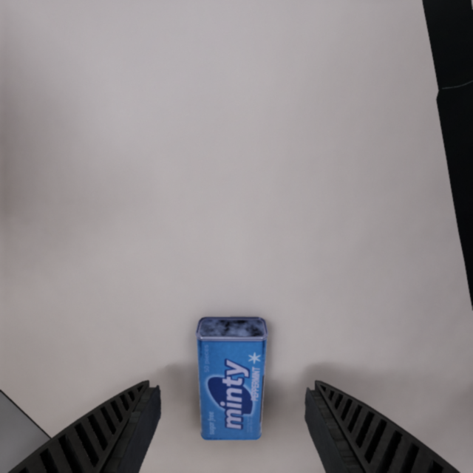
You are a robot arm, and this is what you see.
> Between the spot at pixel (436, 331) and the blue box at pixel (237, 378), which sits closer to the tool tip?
The blue box.
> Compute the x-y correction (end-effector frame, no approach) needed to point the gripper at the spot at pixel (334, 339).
Right 6.4cm and up 2.0cm.
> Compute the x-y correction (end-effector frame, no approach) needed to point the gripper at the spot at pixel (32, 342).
Left 12.7cm and up 1.9cm.
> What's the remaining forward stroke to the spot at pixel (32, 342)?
2.0cm.
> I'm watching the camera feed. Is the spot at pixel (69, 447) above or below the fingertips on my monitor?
Below.
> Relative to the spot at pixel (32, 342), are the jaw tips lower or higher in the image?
Lower.
